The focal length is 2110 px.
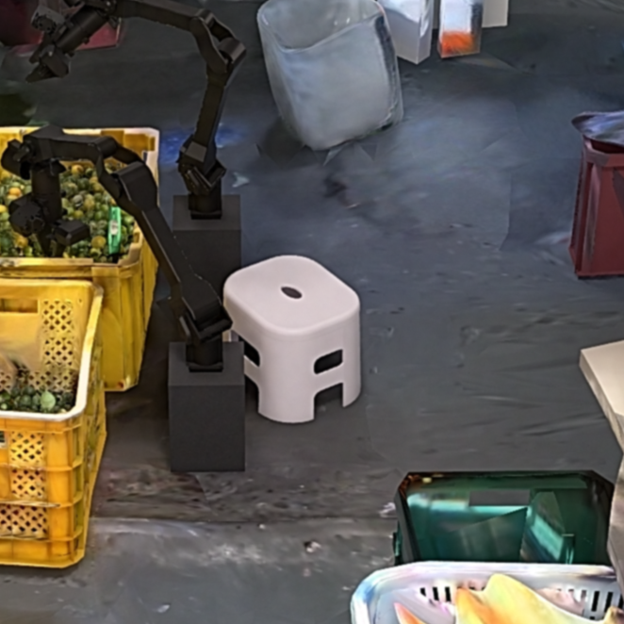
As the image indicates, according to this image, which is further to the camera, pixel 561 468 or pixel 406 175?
pixel 406 175

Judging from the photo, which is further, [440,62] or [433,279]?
[440,62]

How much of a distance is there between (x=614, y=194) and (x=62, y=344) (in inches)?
47.08

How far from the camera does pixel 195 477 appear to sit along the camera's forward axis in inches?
155.57

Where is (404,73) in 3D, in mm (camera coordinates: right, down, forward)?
(229, -588, 5222)

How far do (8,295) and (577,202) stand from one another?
49.99 inches

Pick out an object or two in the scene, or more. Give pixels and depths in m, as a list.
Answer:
- white plastic stool [278, 313]: 4.036 m
- whitish-grey container [347, 57]: 4.795 m
- yellow crate [72, 468]: 3.568 m

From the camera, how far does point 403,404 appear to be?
4.152m

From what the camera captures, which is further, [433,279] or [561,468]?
[433,279]

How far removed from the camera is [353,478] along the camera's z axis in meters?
3.955

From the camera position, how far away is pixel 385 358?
14.012 ft

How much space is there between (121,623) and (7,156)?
997 millimetres

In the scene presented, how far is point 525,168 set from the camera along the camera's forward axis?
483.6cm

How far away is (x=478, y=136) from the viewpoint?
195.05 inches

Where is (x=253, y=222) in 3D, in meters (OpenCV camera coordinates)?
(-0.131, -0.198, 4.678)

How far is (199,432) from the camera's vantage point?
3.912 m

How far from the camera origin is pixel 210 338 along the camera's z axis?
3.853m

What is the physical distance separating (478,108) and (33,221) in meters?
1.441
